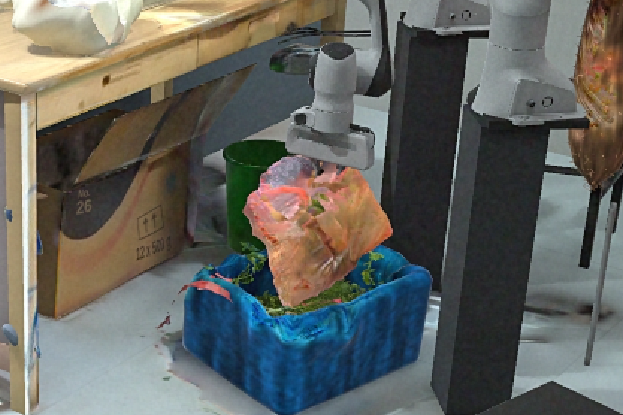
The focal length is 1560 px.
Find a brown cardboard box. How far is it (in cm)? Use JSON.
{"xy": [112, 193], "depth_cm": 375.9}
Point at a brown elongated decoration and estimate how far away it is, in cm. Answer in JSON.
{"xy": [602, 154], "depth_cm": 332.3}
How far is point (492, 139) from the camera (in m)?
3.098
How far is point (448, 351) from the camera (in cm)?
334.3
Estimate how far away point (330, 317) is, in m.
3.312
